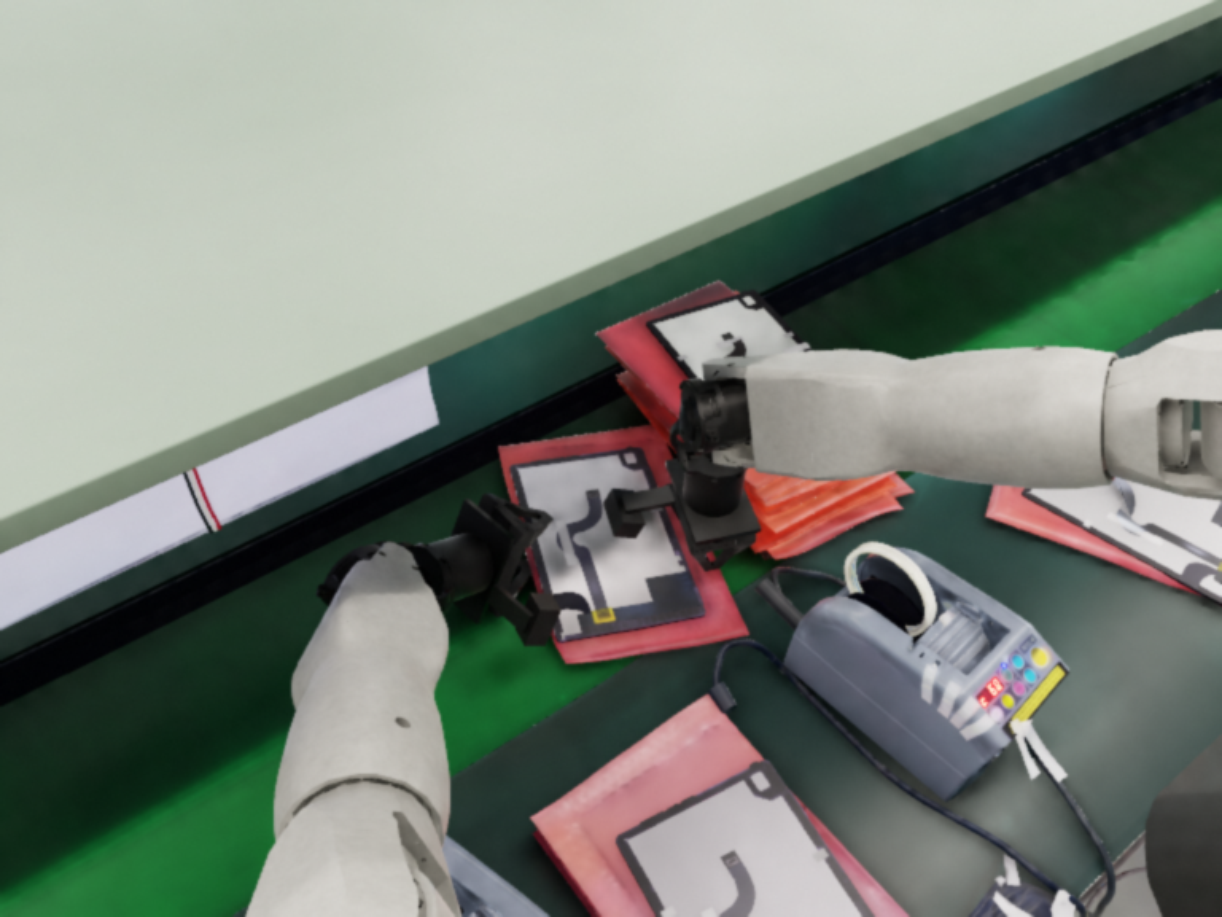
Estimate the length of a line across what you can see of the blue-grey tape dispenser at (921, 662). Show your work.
Actual size ≈ 16.8 cm
Edge pixels: (862, 732), (981, 591)
Size in pixels = √((981 - 862)² + (732 - 591)²) = 185 px
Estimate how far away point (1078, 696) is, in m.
1.033
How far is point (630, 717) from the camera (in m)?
0.996
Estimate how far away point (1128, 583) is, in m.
1.128
